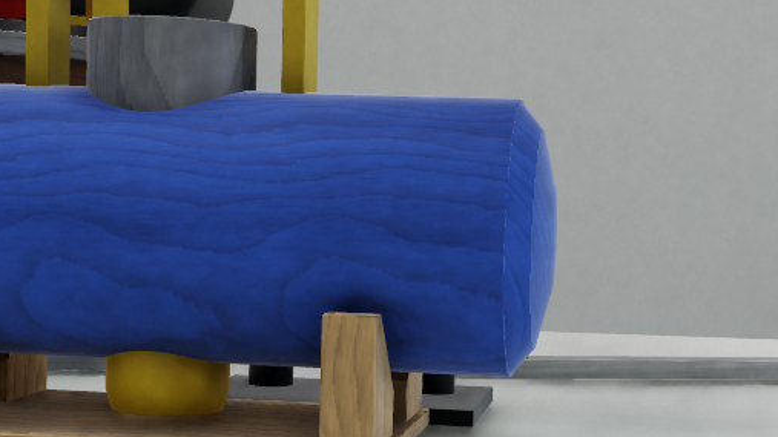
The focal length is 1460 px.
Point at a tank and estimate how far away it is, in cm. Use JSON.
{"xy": [14, 236], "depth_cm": 32.6}
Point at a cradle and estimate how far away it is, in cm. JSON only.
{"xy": [283, 407], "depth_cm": 38.2}
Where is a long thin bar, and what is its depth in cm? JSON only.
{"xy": [768, 368], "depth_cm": 52.0}
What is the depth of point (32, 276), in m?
0.328
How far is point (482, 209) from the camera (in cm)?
31.5
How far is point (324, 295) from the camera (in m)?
0.322
